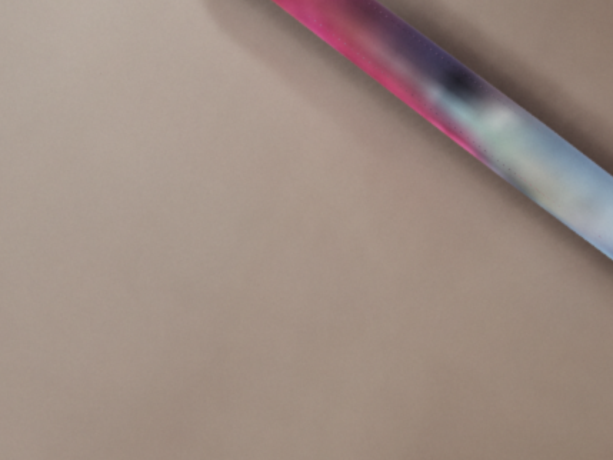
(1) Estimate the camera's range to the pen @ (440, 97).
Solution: 18.9 cm.
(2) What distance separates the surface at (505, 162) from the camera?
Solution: 18.6 cm.
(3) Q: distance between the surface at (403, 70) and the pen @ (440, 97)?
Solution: 0.8 cm.
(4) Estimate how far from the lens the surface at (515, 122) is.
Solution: 18.5 cm.
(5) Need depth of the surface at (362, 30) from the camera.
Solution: 19.4 cm.
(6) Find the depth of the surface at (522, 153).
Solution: 18.4 cm.
